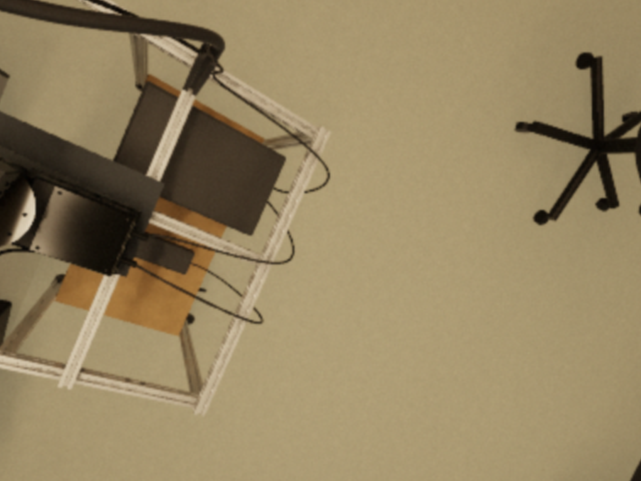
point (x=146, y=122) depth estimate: 70.7cm
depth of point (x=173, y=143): 65.1cm
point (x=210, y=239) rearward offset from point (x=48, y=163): 12.8cm
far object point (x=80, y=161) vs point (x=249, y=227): Point (x=249, y=227)
